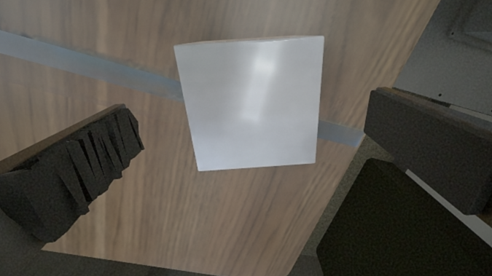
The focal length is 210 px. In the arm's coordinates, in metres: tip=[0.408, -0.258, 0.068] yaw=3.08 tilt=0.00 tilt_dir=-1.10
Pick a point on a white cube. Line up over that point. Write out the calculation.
White cube: at (252, 122)
Spot straight below the gripper: (251, 108)
Gap right in the image ≈ -0.001 m
Gap up in the image ≈ -0.008 m
Image right, in the arm's axes = (cos(yaw), sin(yaw)) = (cos(3.08), sin(3.08)) = (-0.998, 0.062)
Image up, in the arm's axes = (-sin(yaw), cos(yaw)) = (-0.062, -0.998)
Move = gap right * image right + gap up * image up = -0.001 * (-0.998, 0.062) + (-0.008) * (-0.062, -0.998) = (0.001, 0.008) m
Goal = tip + move = (0.408, -0.258) + (0.001, 0.008) = (0.409, -0.250) m
Length of the move = sqrt(0.001^2 + 0.008^2) = 0.008 m
Lined up to begin with (within 0.02 m)? 0.008 < 0.02, so yes
